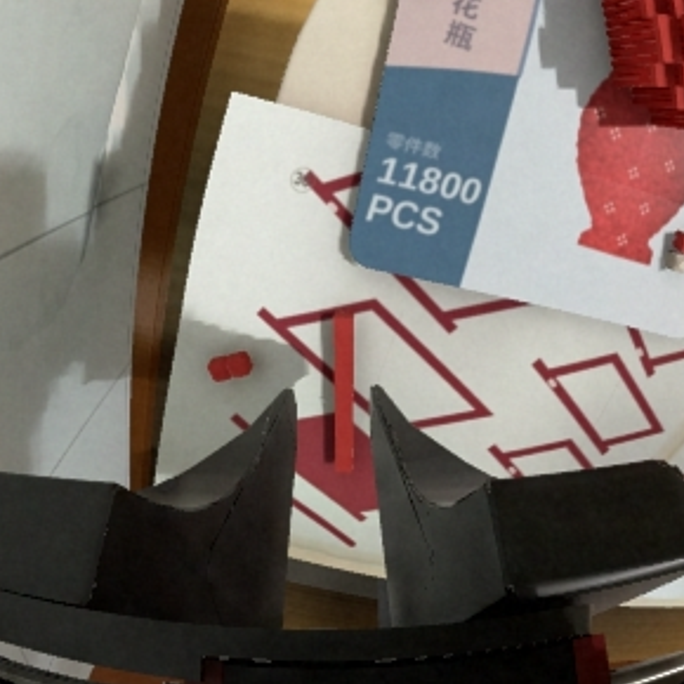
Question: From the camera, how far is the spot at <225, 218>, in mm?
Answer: About 166 millimetres

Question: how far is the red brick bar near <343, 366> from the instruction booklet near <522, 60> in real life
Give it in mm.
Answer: About 122 millimetres

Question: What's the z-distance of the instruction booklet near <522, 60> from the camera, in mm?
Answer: About 136 millimetres

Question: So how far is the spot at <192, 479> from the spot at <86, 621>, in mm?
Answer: About 53 millimetres

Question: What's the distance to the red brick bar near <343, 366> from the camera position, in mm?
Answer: About 181 millimetres

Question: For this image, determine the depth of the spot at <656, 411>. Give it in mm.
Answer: About 194 millimetres

